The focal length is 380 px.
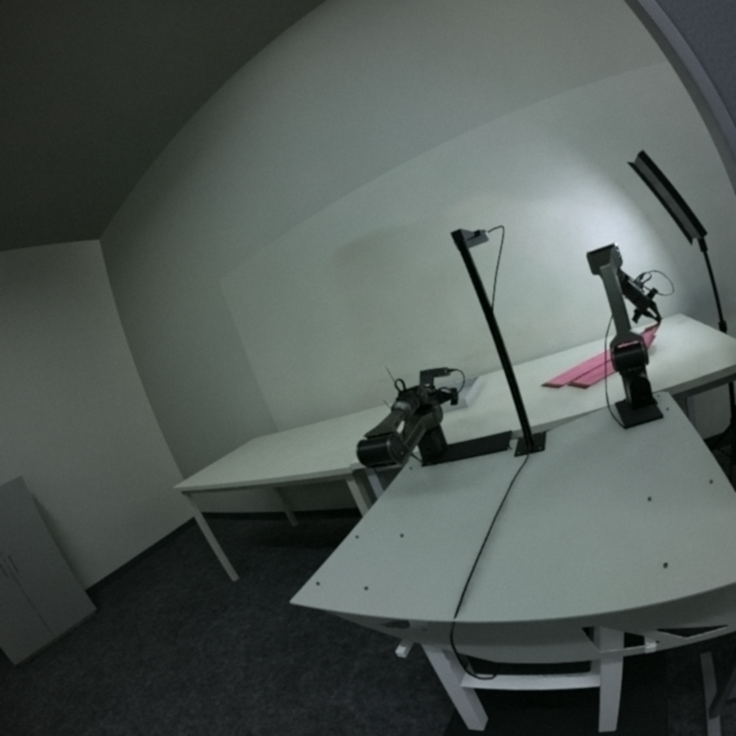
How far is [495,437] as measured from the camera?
100.8 centimetres

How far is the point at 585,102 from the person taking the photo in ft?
4.037

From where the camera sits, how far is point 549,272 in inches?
61.43

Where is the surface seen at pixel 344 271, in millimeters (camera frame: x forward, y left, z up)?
(2035, 130, 532)

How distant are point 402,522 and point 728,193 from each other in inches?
77.20

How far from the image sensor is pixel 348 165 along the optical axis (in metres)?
1.847

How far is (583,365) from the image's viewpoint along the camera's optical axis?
1272 mm

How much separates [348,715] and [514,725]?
64.4cm

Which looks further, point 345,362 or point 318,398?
point 318,398

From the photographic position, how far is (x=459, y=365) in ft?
6.183

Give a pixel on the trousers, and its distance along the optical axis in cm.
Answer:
(596, 364), 121.1 cm

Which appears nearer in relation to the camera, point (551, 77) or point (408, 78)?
point (551, 77)

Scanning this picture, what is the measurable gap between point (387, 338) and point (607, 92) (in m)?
1.730

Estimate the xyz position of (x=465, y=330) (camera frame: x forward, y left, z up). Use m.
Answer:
(1.822, -0.482, 0.188)

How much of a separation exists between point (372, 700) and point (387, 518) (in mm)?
823

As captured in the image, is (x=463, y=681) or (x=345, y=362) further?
(x=345, y=362)

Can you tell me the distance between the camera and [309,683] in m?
1.106

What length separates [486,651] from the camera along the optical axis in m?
0.479
